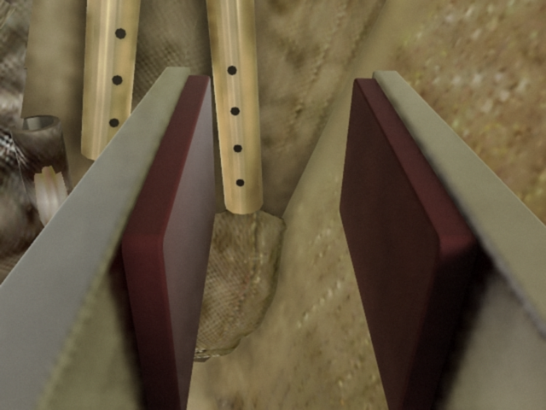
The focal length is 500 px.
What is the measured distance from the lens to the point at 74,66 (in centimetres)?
16.0

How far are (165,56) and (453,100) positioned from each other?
9.4 cm

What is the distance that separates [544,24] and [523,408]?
0.394 ft

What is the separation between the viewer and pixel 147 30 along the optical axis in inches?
6.32

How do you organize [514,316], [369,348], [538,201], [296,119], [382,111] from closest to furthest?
[514,316], [382,111], [538,201], [369,348], [296,119]

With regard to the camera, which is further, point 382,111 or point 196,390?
point 196,390

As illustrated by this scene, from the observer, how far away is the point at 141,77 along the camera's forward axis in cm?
16.8

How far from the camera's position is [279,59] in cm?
17.8

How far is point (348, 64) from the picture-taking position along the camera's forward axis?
18.6 cm

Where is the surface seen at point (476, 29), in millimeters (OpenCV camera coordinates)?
(58, -50, 141)

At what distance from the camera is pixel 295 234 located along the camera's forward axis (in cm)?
20.3

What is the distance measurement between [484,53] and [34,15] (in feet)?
0.434

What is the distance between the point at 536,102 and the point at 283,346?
0.127m

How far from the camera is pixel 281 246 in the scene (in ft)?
0.685

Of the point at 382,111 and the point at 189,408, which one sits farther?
the point at 189,408

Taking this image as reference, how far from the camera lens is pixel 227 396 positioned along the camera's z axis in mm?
229

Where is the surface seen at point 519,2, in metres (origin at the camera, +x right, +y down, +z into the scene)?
(0.065, -0.053, 0.130)
